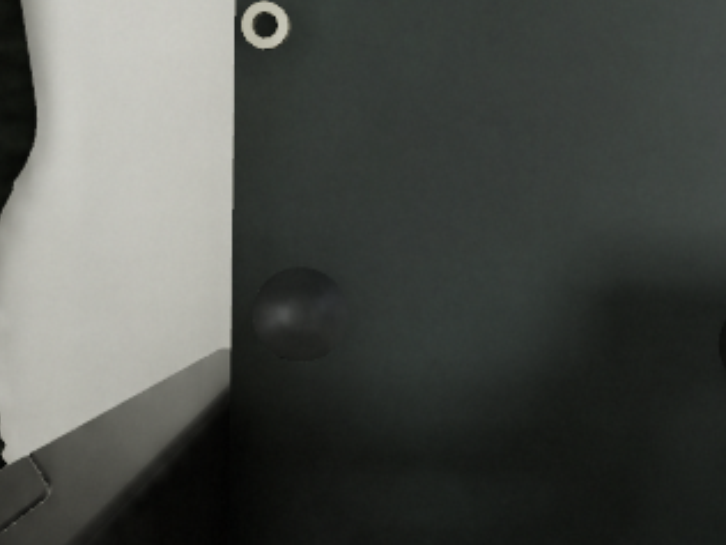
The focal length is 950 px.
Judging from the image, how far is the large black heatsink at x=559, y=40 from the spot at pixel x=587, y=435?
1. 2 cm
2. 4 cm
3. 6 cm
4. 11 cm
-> 2
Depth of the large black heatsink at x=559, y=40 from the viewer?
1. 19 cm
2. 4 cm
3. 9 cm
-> 3
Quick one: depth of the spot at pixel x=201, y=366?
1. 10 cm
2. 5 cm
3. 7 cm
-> 1
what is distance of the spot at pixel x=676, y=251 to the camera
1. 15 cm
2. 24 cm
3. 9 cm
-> 3
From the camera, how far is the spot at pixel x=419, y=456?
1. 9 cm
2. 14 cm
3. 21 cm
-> 1
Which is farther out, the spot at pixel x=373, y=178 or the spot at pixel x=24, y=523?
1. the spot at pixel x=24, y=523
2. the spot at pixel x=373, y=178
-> 2
